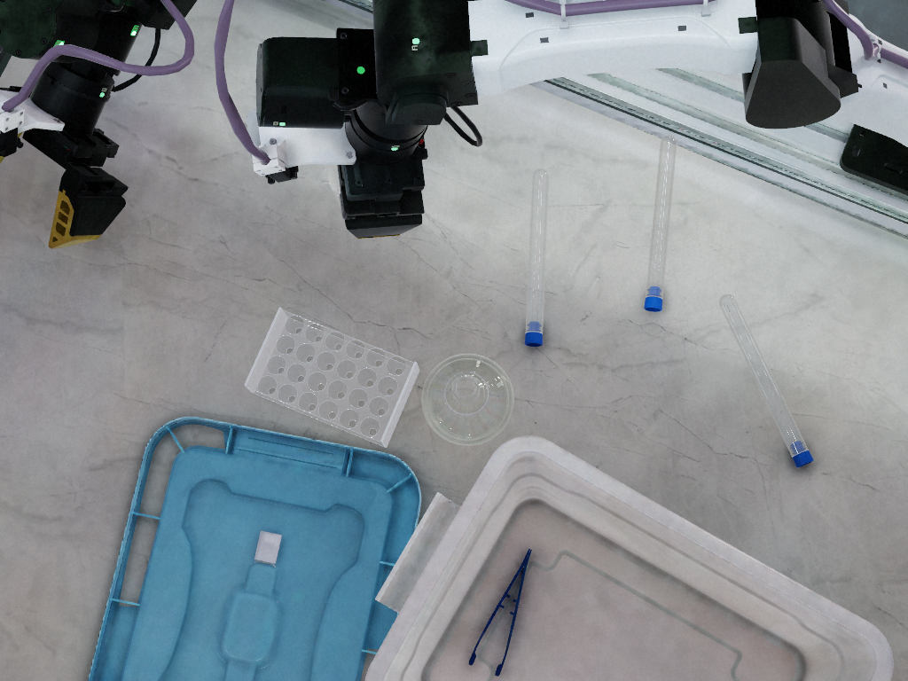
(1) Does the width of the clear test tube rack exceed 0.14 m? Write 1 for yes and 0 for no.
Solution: 0
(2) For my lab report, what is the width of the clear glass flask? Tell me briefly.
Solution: 0.08 m or so.
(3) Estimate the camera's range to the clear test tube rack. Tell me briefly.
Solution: Maybe 1.25 m.
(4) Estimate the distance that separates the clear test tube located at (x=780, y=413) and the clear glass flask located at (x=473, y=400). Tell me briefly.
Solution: Just about 0.27 m.
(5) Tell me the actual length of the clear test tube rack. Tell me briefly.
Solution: Around 0.13 m, longest side.
